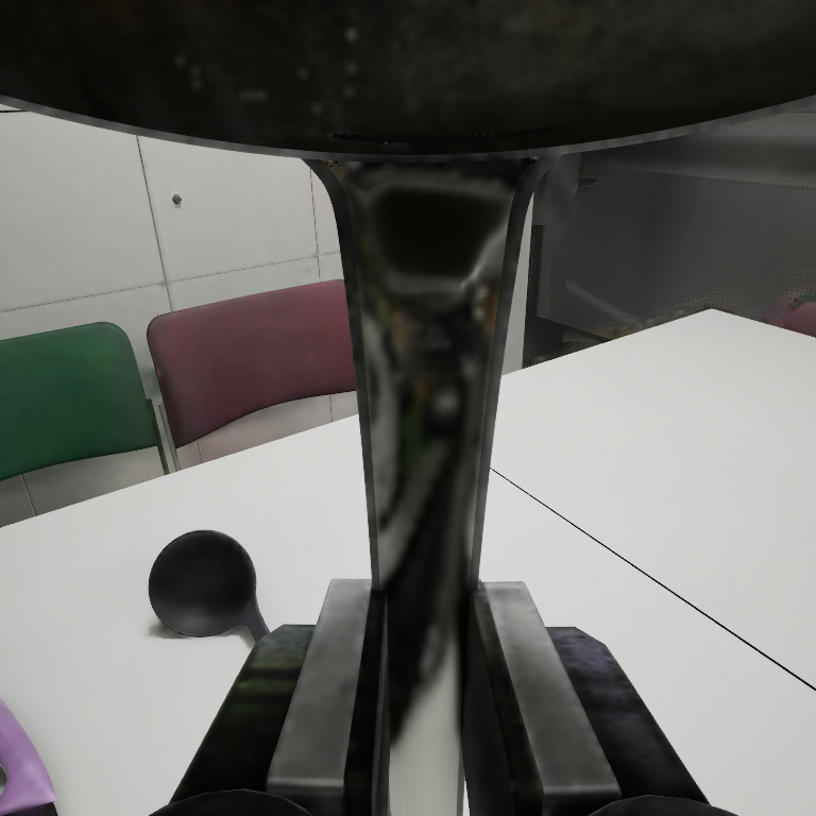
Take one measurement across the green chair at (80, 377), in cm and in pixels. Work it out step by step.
Actual size ≈ 26.6 cm
Edge pixels: (79, 325), (84, 458)
Size in pixels = sqrt((84 - 79)^2 + (458 - 325)^2) = 133 px
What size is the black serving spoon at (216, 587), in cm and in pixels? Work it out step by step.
Actual size ≈ 9.1 cm
Edge pixels: (151, 603), (257, 578)
Size in pixels = sqrt((257 - 151)^2 + (603 - 578)^2) = 109 px
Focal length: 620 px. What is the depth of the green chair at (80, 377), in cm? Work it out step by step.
Distance = focal length * actual size / size in pixels = 620 * 26.6 / 133 = 124.0 cm
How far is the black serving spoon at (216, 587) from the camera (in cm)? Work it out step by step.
Distance = focal length * actual size / size in pixels = 620 * 9.1 / 109 = 51.8 cm
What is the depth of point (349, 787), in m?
0.037
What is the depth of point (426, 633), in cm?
6.7
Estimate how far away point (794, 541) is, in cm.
63.0
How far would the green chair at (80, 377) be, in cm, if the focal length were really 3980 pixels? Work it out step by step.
Distance = focal length * actual size / size in pixels = 3980 * 26.6 / 133 = 796.0 cm
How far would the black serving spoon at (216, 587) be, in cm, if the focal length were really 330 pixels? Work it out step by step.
Distance = focal length * actual size / size in pixels = 330 * 9.1 / 109 = 27.6 cm
